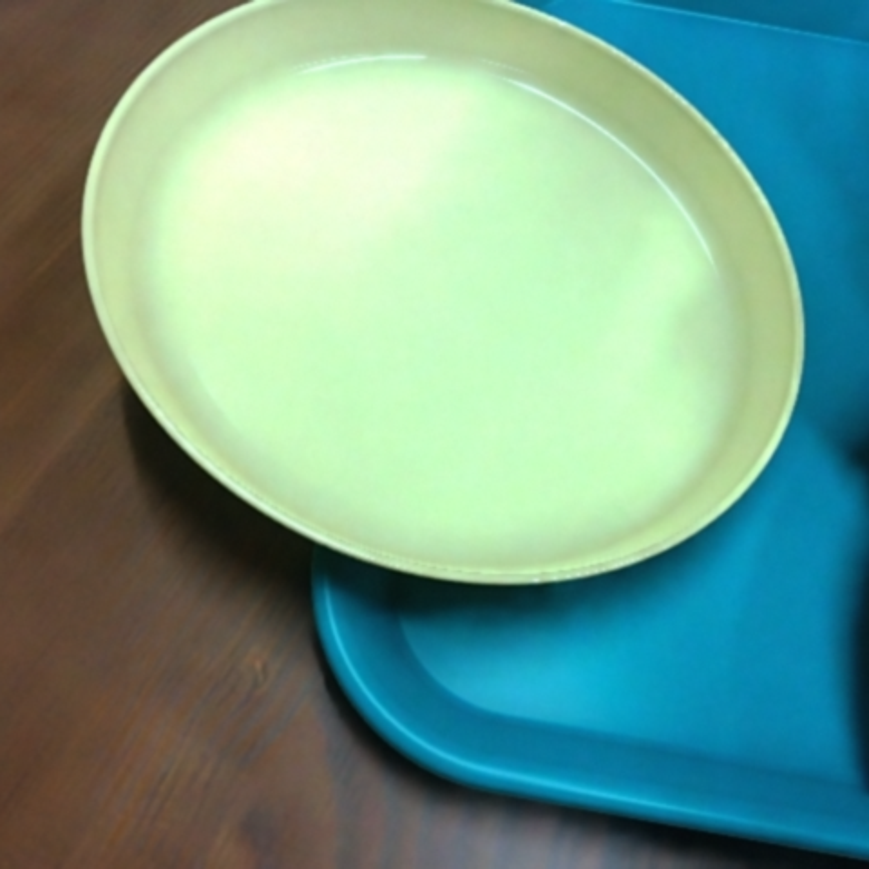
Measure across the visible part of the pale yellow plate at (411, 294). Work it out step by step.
True size ≈ 18.4 cm
Edge pixels: (90, 292), (800, 292)
Apparent size = 800 − 90 = 710 px
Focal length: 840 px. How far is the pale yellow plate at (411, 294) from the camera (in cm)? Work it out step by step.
Distance from the camera = focal length × true size ÷ apparent size = 840 × 18.4 ÷ 710 = 21.8 cm
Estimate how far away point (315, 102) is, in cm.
24.5
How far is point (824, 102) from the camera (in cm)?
30.7
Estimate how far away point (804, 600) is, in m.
0.21
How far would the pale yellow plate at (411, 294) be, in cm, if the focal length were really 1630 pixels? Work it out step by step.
Distance from the camera = focal length × true size ÷ apparent size = 1630 × 18.4 ÷ 710 = 42.2 cm
